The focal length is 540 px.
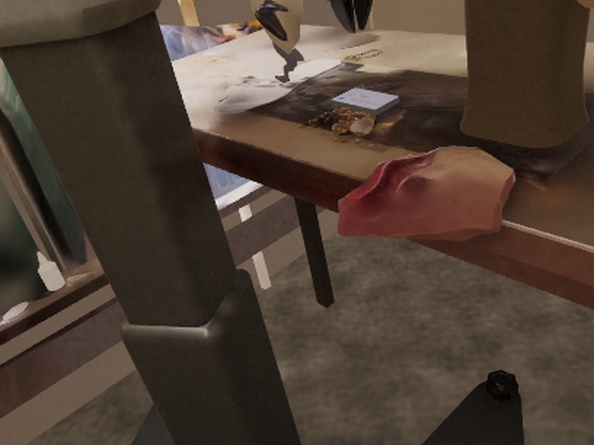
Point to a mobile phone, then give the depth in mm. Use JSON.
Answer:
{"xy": [374, 105], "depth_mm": 676}

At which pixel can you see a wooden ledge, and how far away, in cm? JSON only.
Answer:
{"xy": [57, 354], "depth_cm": 110.4}

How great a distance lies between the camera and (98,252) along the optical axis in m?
0.552

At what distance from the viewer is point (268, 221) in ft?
4.504

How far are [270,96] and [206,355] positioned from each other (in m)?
0.392

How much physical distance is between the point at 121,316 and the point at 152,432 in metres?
0.270

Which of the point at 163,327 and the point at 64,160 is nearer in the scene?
the point at 64,160

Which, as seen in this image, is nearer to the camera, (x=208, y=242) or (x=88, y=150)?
(x=88, y=150)

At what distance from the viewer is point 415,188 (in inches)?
18.42

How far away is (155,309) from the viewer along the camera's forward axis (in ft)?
1.889

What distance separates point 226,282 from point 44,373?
674 millimetres

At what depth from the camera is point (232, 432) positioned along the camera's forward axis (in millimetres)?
646

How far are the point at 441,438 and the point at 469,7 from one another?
0.831m

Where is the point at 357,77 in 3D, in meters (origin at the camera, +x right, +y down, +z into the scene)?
(0.091, -0.217, 0.814)

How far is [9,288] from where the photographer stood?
1.083 m

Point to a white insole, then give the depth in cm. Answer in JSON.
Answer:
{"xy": [242, 99], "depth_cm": 80.6}

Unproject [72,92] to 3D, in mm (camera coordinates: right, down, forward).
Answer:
(-181, -105, 455)

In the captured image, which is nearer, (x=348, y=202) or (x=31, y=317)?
(x=348, y=202)

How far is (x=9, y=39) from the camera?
435 mm

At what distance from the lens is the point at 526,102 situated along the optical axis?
51.4 cm
